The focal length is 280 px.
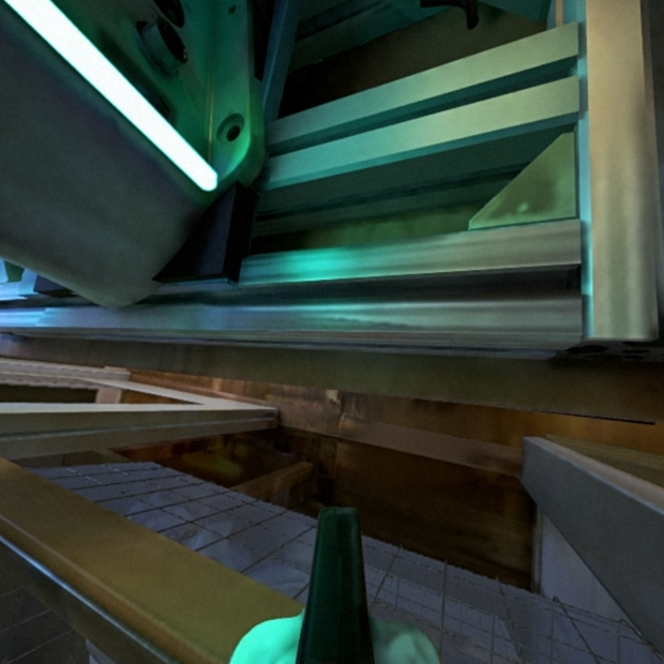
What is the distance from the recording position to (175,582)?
107mm

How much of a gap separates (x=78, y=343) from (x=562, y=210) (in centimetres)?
34.9

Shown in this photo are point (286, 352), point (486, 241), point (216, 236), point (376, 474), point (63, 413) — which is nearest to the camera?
point (486, 241)

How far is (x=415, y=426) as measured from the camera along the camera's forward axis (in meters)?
0.896

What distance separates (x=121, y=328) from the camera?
17.0cm

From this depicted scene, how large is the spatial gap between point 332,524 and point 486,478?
3.061 ft

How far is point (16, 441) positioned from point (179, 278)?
22.71 inches

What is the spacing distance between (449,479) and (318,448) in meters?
0.461

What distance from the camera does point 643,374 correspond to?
9.7 centimetres

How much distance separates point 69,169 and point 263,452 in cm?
115.6

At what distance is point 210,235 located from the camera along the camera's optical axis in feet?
0.457

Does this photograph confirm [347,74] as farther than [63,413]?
No

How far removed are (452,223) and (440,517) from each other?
3.119 feet

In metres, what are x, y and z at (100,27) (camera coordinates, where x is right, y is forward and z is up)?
(-0.079, 0.109, 0.104)

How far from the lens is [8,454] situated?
0.458 m

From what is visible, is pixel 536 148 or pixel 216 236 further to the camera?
pixel 216 236

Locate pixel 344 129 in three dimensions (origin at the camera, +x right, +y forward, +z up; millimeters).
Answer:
(7, 137, 93)

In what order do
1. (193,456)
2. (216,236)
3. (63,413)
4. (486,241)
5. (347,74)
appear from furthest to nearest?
(193,456) > (63,413) > (347,74) > (216,236) > (486,241)

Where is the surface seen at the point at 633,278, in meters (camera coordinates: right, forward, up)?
(0.086, 0.076, 0.015)

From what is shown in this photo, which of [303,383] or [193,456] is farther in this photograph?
[193,456]

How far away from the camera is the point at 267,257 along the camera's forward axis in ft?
0.442

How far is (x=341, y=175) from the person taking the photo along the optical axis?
0.132 metres

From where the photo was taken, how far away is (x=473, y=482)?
30.96 inches
